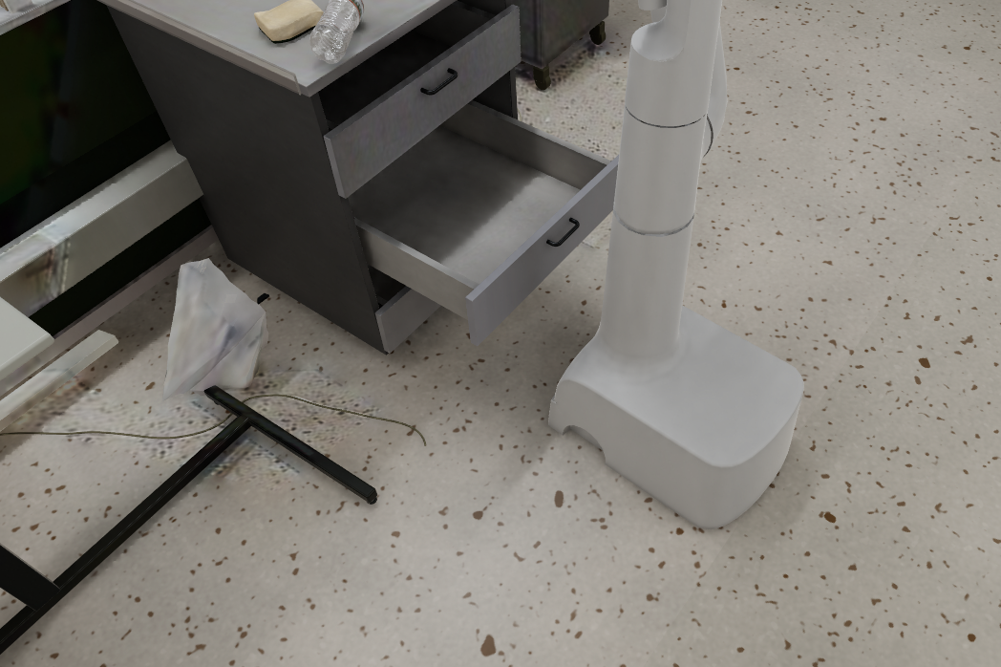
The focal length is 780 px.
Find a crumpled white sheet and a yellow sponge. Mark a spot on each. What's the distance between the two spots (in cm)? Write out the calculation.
Crumpled white sheet: at (228, 327), depth ≈ 185.8 cm
Yellow sponge: at (298, 16), depth ≈ 144.2 cm
Gap across the image ≈ 60.1 cm
Depth gap = 185.8 - 144.2 = 41.6 cm
Total distance = sqrt(gap across the image^2 + depth gap^2) = sqrt(60.1^2 + 41.6^2) = 73.1 cm
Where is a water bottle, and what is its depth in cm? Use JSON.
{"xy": [342, 20], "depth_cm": 139.0}
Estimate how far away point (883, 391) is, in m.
1.975
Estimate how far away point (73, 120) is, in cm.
169.8
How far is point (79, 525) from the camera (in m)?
1.788
